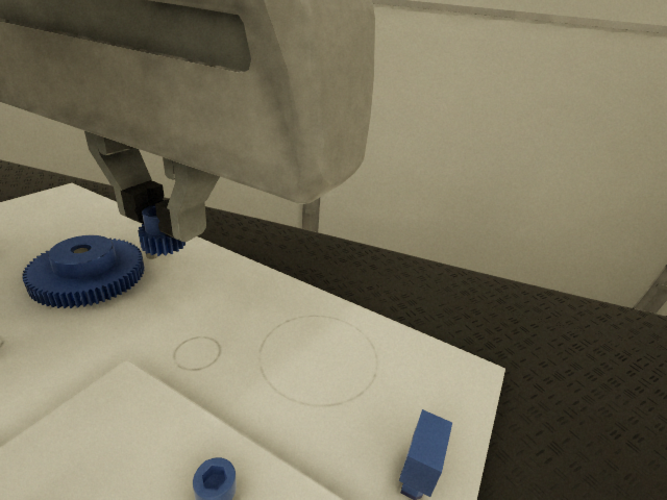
Query: The small blue fastener at (216, 474) or the spot at (34, 105), farther from camera?
Result: the spot at (34, 105)
Query: Estimate how far the spot at (34, 105) lies from the small blue fastener at (216, 474) in the physical scene. Round it.
Result: ~18 centimeters
Query: Is the distance from the camera to the spot at (271, 323) greater than the distance to the spot at (271, 26)? True or false?
Result: true
Query: is the spot at (60, 296) closer than 10 centimeters to the camera
True or false?
Result: false
Query: how far away is the spot at (279, 66) from the camera in this shot
Round it.
Result: ~11 centimeters
Query: Give an estimate of the distance between the spot at (46, 324) and the spot at (271, 26). Round it.
Result: ~19 centimeters
Query: As seen in the photo, which lies farther from the camera: the spot at (46, 324) or the spot at (249, 447)?
Result: the spot at (46, 324)
Query: I want to know how far the spot at (249, 447) is from the spot at (60, 296). Round it.
Result: ~14 centimeters
